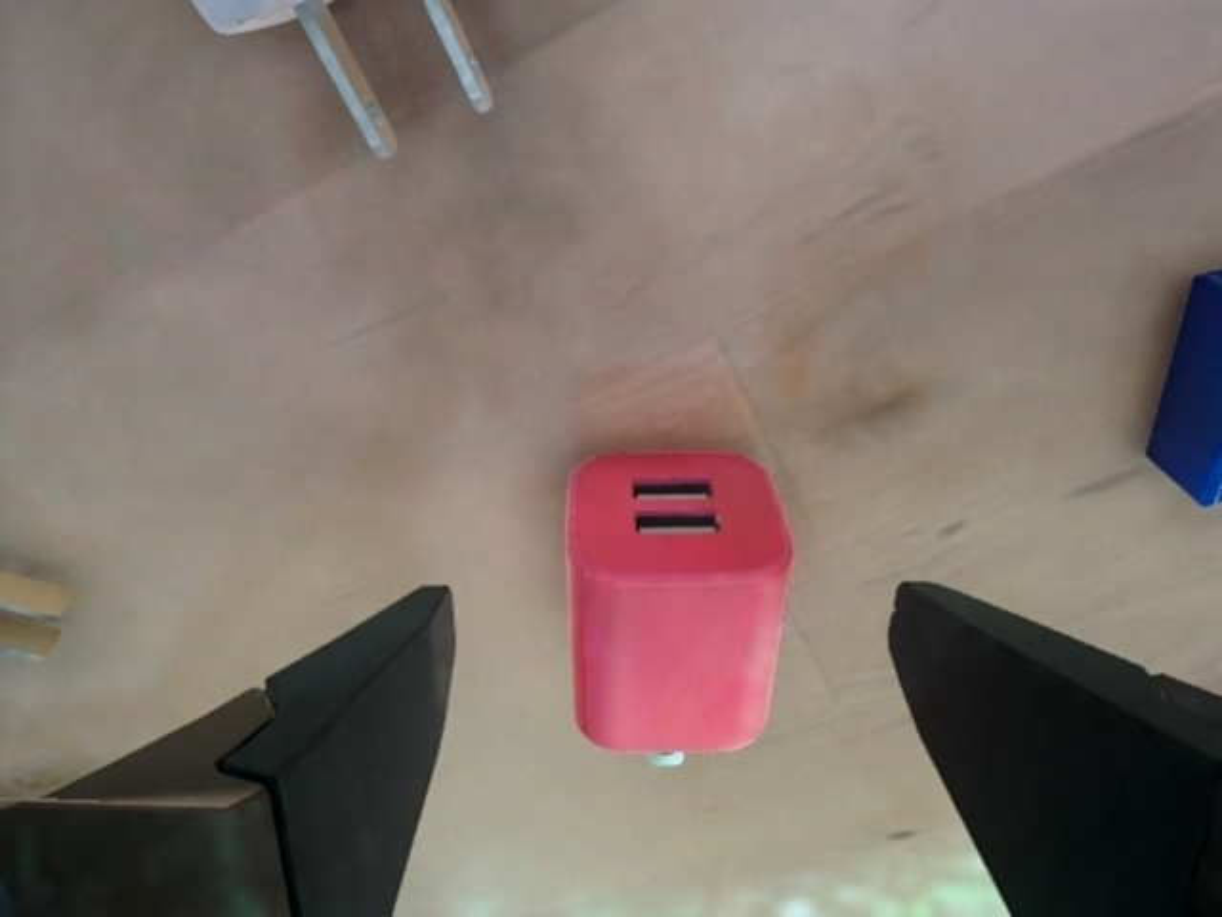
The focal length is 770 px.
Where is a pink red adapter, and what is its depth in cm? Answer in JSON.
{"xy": [694, 682], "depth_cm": 11.5}
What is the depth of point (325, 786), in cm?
6.5
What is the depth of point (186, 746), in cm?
6.1
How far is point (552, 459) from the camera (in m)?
0.133
